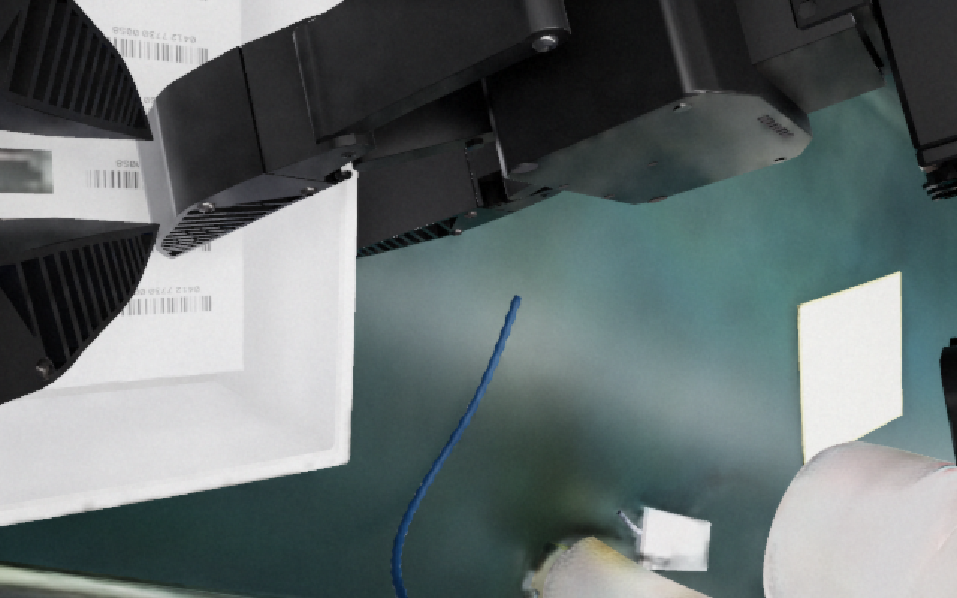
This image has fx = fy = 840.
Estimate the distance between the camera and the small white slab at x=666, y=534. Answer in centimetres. Roughly 42.3cm
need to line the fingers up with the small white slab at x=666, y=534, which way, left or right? Right
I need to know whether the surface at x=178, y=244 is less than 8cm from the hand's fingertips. Yep
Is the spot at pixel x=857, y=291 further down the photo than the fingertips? Yep
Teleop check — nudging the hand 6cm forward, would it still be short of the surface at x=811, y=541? Yep
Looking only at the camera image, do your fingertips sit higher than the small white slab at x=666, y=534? Yep
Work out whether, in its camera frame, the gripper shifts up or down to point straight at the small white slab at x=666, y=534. Down
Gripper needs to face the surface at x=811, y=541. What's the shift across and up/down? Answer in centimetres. 18.1cm right, 11.7cm down
